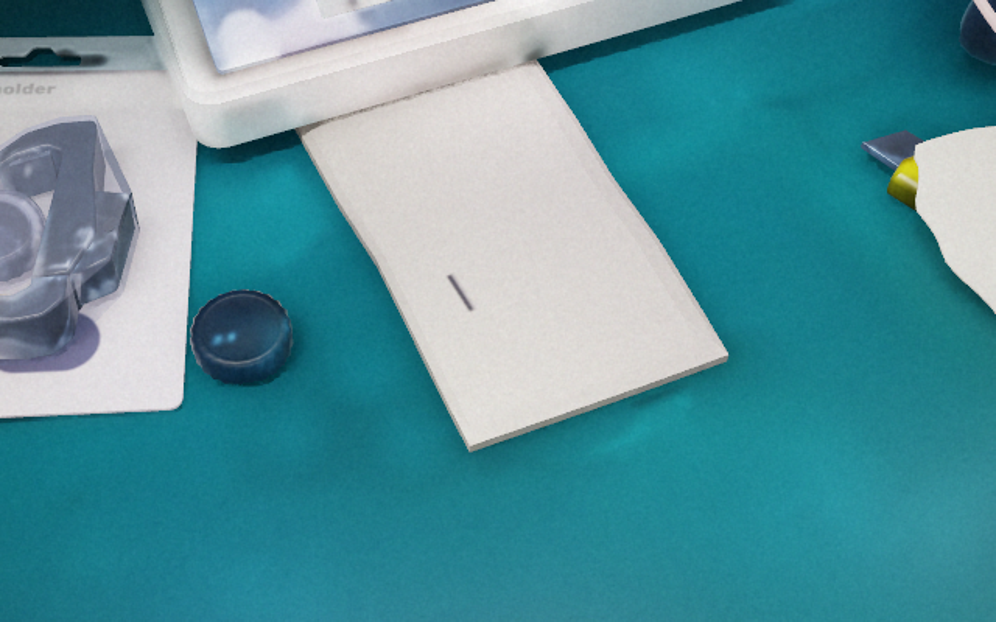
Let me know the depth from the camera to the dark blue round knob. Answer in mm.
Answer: 464
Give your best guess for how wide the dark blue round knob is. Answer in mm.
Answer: 32
